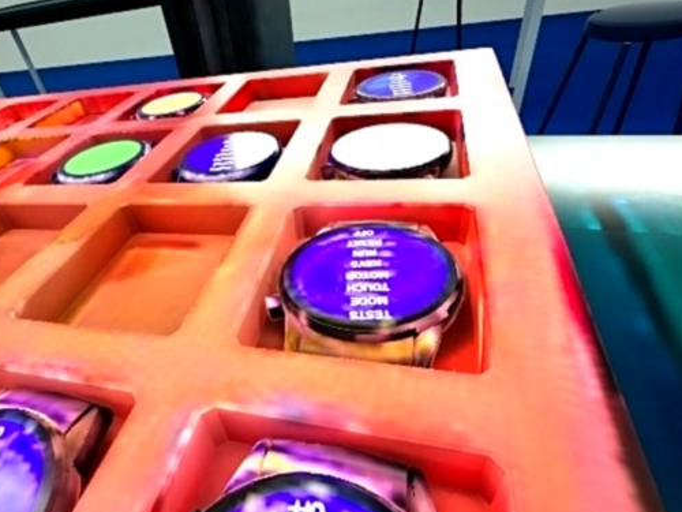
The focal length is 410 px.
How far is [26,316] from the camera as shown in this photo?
3.62 inches

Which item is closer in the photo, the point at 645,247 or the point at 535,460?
the point at 535,460

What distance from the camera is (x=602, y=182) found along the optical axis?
0.565 ft

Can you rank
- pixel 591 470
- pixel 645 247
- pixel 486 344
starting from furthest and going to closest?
pixel 645 247, pixel 486 344, pixel 591 470

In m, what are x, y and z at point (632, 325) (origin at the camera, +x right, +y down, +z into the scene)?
(0.068, 0.019, 0.115)

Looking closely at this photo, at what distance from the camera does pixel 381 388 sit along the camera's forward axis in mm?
70

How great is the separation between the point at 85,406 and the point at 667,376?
124mm

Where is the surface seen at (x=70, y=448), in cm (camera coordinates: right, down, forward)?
(-4.9, 3.5, 6.2)

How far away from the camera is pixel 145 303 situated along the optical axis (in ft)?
0.35

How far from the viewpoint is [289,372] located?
7.3cm

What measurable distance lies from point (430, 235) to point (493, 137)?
0.06 m

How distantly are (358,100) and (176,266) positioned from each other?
0.12 meters

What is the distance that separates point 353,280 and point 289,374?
30mm

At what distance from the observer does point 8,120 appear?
26.2cm

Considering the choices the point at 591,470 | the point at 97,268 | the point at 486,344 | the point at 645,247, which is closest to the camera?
the point at 591,470

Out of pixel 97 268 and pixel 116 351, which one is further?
pixel 97 268

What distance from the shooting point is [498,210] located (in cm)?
11.3

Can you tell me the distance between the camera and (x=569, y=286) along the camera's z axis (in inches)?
3.55

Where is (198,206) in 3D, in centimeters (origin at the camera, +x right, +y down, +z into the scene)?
(-4.8, -1.5, 12.8)

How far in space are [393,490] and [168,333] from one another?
0.07 meters

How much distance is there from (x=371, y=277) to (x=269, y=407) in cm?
4.0

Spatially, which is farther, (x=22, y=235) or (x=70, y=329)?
(x=22, y=235)

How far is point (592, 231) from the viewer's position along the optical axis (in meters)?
0.15
